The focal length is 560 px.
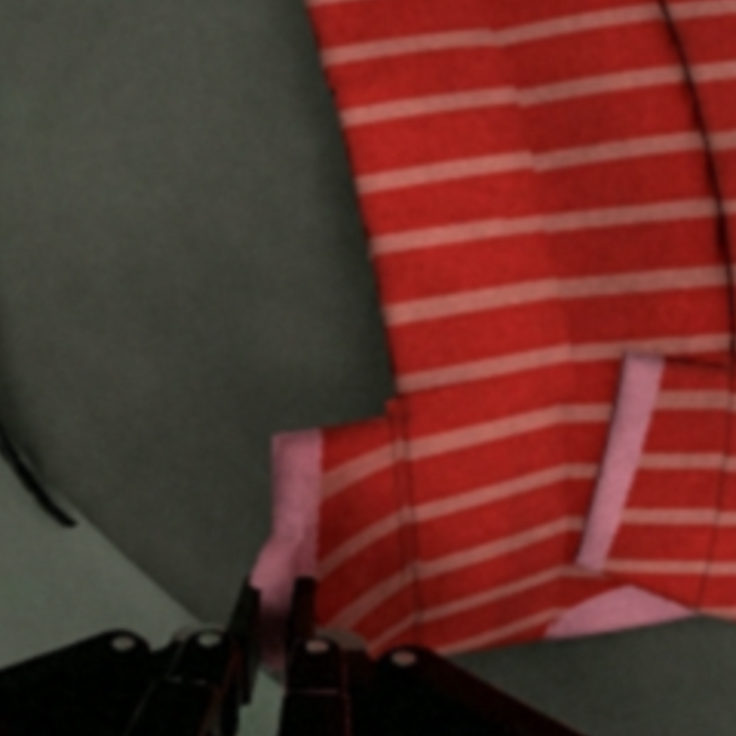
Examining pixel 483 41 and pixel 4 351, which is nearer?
pixel 483 41

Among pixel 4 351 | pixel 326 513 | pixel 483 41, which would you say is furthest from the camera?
pixel 4 351

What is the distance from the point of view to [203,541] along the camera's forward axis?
1.071ft

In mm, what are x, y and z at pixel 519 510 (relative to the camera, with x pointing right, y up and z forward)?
(65, -59, 225)

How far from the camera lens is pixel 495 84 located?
0.647 ft

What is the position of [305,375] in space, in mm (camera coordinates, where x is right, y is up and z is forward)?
(-30, -4, 270)

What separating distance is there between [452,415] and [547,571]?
9.6 cm

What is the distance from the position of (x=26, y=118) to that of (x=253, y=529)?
0.30 meters

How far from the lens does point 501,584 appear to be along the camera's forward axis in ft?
0.76

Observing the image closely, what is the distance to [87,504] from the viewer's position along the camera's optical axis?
36.3cm

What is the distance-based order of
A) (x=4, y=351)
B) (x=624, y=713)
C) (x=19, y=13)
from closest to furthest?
(x=624, y=713) < (x=19, y=13) < (x=4, y=351)

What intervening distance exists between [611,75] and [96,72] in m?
0.27

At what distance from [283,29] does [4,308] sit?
279 millimetres

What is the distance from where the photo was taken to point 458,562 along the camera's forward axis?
0.22 m

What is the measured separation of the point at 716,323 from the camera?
19.4 centimetres

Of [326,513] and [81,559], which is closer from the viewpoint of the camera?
[326,513]

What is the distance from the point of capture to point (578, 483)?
0.755ft

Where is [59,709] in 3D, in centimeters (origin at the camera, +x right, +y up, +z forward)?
(-5.8, -6.7, 8.3)

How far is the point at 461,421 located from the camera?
0.21m

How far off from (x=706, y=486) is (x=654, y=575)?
48 millimetres

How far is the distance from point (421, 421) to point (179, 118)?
0.19m

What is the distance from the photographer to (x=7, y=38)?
0.28m

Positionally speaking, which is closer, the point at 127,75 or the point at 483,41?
the point at 483,41
